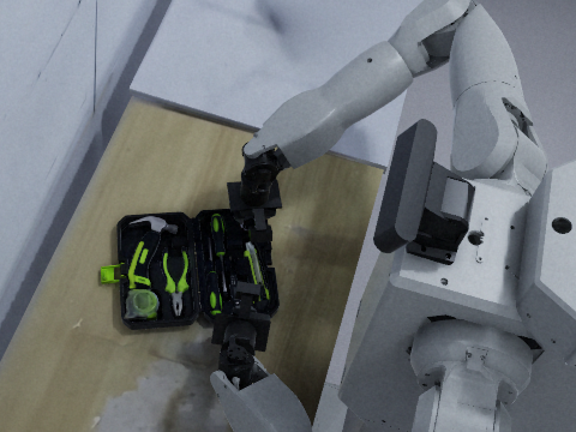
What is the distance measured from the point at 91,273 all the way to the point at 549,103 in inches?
77.35

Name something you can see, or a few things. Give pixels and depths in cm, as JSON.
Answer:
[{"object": "green handled pliers", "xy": [184, 287], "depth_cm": 177.7}, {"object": "green tape measure", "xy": [145, 299], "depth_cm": 174.3}, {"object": "green handled screwdriver", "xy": [220, 252], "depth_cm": 181.8}, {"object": "small screwdriver", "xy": [215, 295], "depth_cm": 176.2}]

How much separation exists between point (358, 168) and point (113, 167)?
21.27 inches

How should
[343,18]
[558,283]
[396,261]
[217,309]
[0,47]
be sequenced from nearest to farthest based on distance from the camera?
[558,283] < [396,261] < [0,47] < [217,309] < [343,18]

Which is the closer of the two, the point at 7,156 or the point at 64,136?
the point at 7,156

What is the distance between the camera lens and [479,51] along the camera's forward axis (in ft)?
4.782

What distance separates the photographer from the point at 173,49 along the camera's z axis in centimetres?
211.8

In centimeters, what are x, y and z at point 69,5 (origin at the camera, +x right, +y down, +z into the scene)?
(-38.6, -37.2, 157.6)

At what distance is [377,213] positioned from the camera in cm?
284.2

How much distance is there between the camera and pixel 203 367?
1.719m

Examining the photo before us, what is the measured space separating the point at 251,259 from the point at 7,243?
476mm

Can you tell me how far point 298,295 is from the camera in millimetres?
1821

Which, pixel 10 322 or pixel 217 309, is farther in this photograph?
pixel 10 322

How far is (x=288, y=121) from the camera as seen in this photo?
1620mm

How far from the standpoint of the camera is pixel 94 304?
5.785 feet

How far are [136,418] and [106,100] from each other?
0.841m

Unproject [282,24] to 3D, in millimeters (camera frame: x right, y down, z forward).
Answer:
(-13, -471, 2196)

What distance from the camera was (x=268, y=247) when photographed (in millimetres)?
1830
